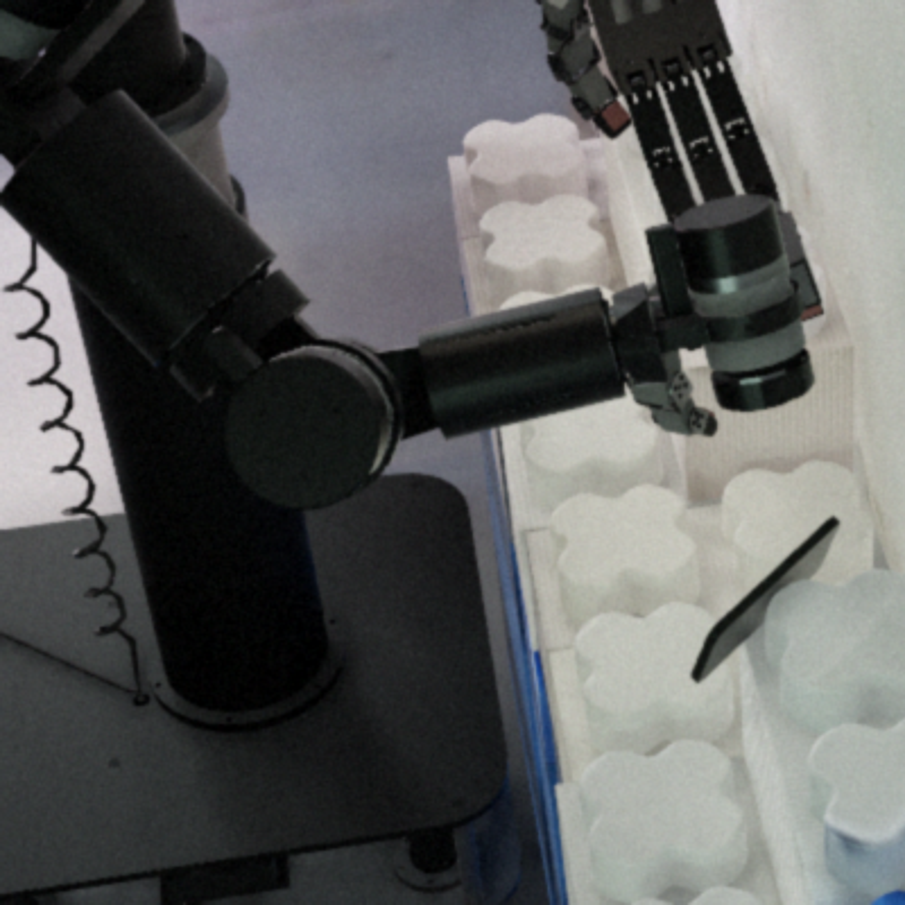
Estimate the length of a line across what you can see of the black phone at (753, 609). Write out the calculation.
True size ≈ 16.2 cm
Edge pixels: (692, 669), (841, 524)
Size in the image = √((841 − 692)² + (669 − 524)²) = 208 px
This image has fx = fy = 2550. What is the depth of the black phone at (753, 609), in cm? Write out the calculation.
Depth = focal length × true size ÷ size in the image = 2550 × 16.2 ÷ 208 = 198.6 cm
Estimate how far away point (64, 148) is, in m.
1.58
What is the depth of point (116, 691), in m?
2.61
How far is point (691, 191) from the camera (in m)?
2.22
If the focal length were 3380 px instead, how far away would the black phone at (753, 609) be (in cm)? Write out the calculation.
Depth = focal length × true size ÷ size in the image = 3380 × 16.2 ÷ 208 = 263.2 cm
